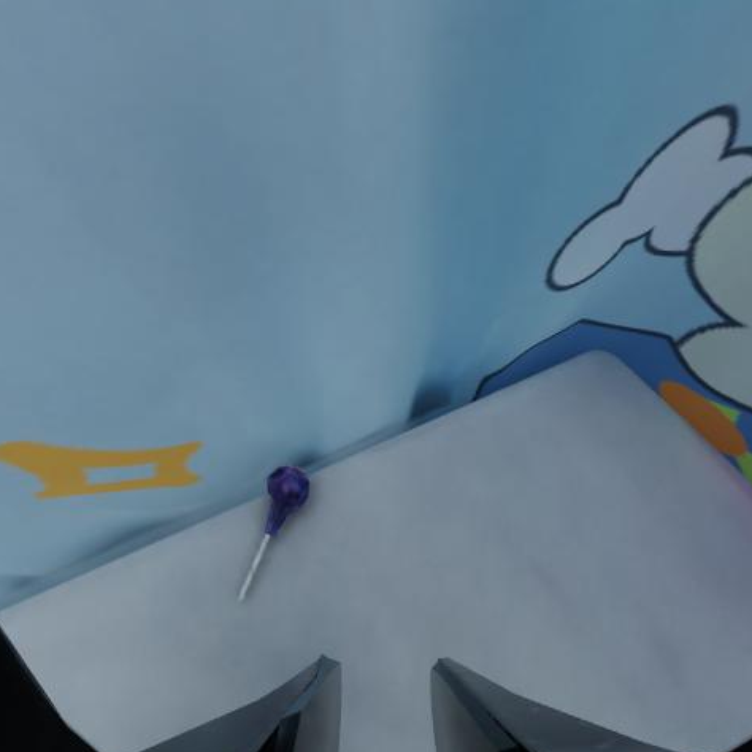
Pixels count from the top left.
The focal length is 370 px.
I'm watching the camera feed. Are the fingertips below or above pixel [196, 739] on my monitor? Above.
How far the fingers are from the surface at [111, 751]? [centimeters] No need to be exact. Approx. 20 cm.
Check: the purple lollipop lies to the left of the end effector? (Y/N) Y.
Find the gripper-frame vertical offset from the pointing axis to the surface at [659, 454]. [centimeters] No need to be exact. Down: 4 cm.
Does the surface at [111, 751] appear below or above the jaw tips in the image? Below.
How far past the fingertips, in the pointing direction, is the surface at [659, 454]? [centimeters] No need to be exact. Approx. 18 cm.
